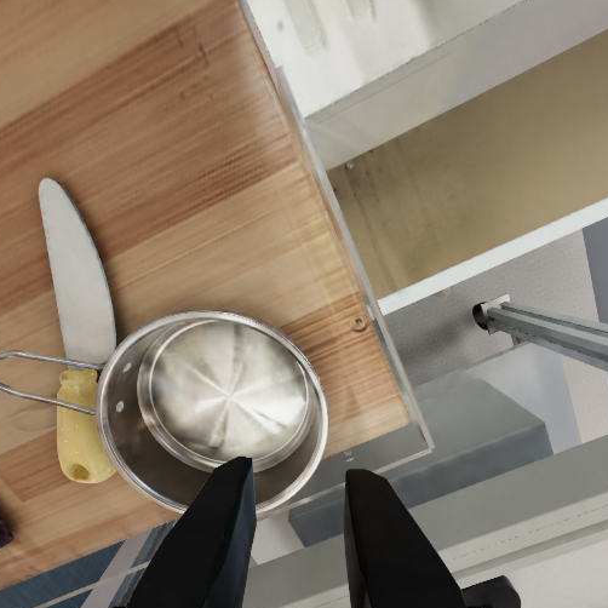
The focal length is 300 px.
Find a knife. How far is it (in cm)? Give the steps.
Position in the image: (85, 277)
Edge pixels: (52, 274), (102, 266)
Span in pixels = sqrt((102 - 52)^2 + (274 - 266)^2) = 51 px
Physical span ≈ 2.3 cm
Distance = focal length * physical span / span in pixels = 300 * 2.3 / 51 = 13.5 cm
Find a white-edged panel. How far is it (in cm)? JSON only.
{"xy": [503, 252], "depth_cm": 20.9}
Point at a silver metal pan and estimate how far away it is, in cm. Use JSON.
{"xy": [190, 374], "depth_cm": 14.8}
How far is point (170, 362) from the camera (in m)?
0.146
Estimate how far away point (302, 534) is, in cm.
40.9
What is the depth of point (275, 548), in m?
0.602
